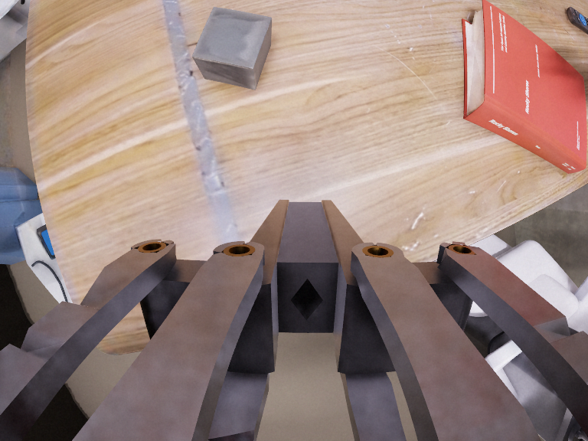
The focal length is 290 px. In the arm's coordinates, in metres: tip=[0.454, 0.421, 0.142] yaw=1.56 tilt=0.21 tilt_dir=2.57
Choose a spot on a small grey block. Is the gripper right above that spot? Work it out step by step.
Small grey block: at (219, 49)
Going straight down, the gripper lands at: (284, 206)
Offset right in the image: about -0.057 m
Offset up in the image: about 0.134 m
Image right, in the arm's axes = (cos(yaw), sin(yaw)) = (cos(1.56), sin(1.56)) = (0.011, 1.000)
Image up, in the arm's axes = (-sin(yaw), cos(yaw)) = (-1.000, 0.011)
Move = offset right * image right + offset up * image up = -0.057 * (0.011, 1.000) + 0.134 * (-1.000, 0.011) = (-0.135, -0.056) m
Goal = tip + move = (0.454, 0.421) + (-0.135, -0.056) = (0.319, 0.365) m
Distance to move = sqrt((-0.135)^2 + (-0.056)^2) = 0.146 m
Lined up (within 0.02 m)? 0.146 >= 0.02, so no
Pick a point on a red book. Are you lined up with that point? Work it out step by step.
Red book: at (511, 78)
Going straight down, the gripper lands at: (284, 206)
Offset right in the image: about 0.264 m
Offset up in the image: about 0.157 m
Image right, in the arm's axes = (cos(yaw), sin(yaw)) = (cos(1.56), sin(1.56)) = (0.011, 1.000)
Image up, in the arm's axes = (-sin(yaw), cos(yaw)) = (-1.000, 0.011)
Move = offset right * image right + offset up * image up = 0.264 * (0.011, 1.000) + 0.157 * (-1.000, 0.011) = (-0.154, 0.266) m
Goal = tip + move = (0.454, 0.421) + (-0.154, 0.266) = (0.300, 0.687) m
Distance to move = sqrt((-0.154)^2 + 0.266^2) = 0.307 m
Lined up (within 0.02 m)? 0.307 >= 0.02, so no
